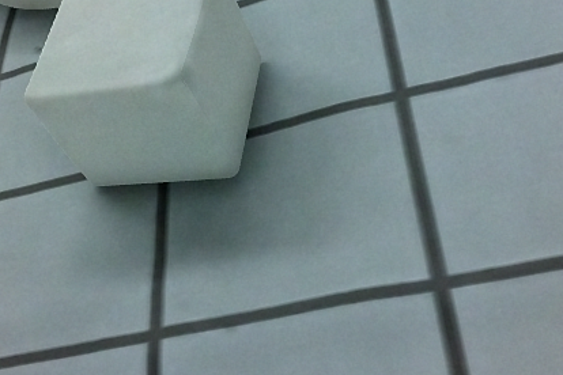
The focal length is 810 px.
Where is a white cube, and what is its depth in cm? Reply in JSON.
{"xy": [112, 41], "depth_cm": 14.3}
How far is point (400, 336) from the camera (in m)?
0.120
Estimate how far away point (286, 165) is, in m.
0.148
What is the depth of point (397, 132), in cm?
14.3
